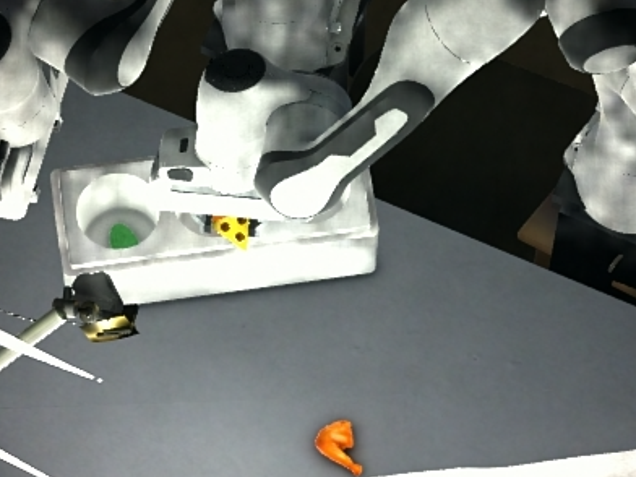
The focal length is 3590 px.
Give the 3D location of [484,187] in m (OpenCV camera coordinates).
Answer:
(0.240, -0.074, 5.196)

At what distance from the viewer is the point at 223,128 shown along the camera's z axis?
13.669 ft

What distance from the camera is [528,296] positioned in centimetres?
457.2

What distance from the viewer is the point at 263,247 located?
446.6 cm

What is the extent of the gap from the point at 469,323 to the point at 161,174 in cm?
51.6

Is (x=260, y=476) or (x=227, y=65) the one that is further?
(x=260, y=476)

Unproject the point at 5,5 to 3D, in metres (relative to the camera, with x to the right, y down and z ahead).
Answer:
(-0.337, -0.252, 3.880)

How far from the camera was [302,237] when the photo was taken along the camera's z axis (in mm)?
4469

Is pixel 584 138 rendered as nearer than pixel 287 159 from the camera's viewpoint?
No

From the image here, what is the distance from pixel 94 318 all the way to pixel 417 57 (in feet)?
1.525

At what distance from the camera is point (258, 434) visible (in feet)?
14.740

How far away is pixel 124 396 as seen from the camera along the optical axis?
4.511 meters

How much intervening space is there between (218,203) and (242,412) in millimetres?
326

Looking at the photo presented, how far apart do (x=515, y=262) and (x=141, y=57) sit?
0.850m

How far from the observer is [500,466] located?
447.9cm

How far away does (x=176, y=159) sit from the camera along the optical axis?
424.9cm
